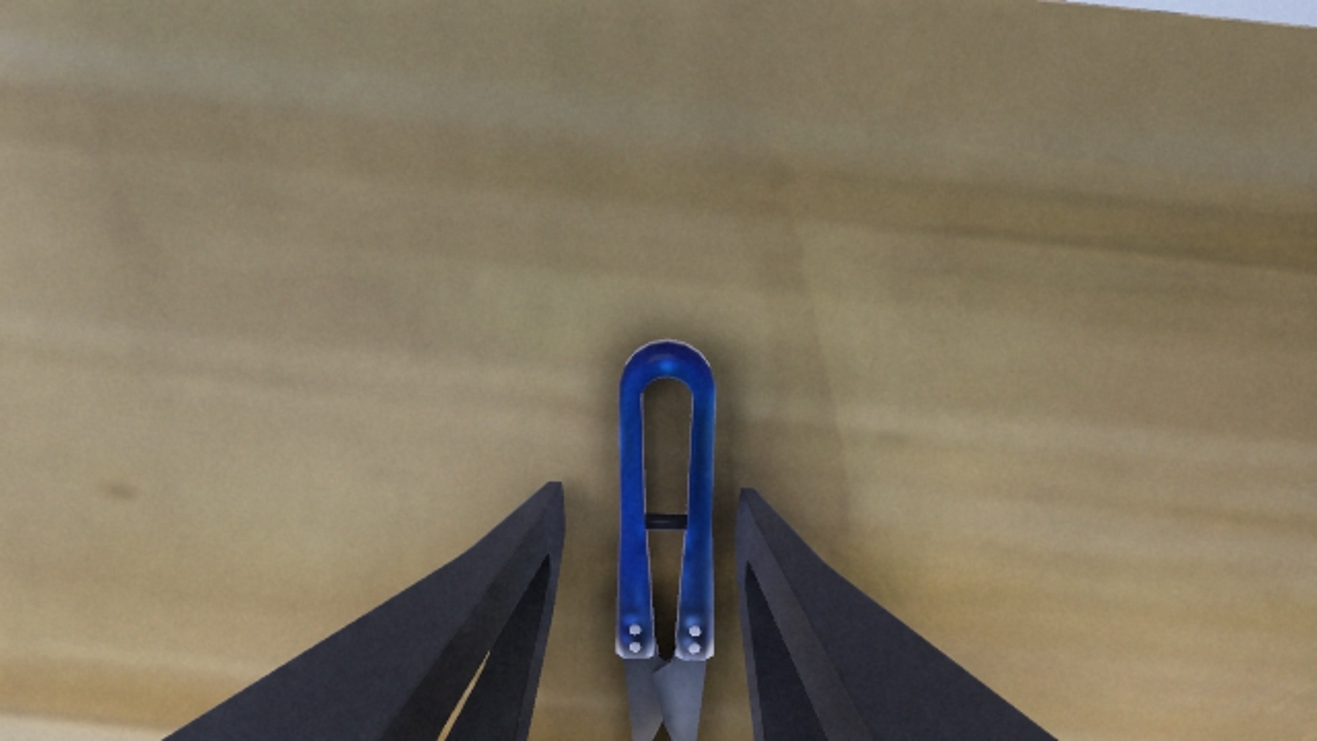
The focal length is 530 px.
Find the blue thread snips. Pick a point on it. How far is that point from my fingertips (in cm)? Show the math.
Where the fingertips would meet: at (650, 507), depth ≈ 11.5 cm
Blue thread snips: at (657, 680), depth ≈ 12.7 cm
Ahead = object depth − fingertip depth = 12.7 − 11.5 = 1.2 cm
Right of the fingertips ≈ 0.1 cm
Down from the fingertips ≈ 4.4 cm
Total distance = √(ahead² + right² + down²) = √(1.2² + 0.1² + 4.4²) = 4.6 cm
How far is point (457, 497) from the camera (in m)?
0.125
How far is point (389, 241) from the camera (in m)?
0.112
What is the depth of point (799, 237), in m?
0.109
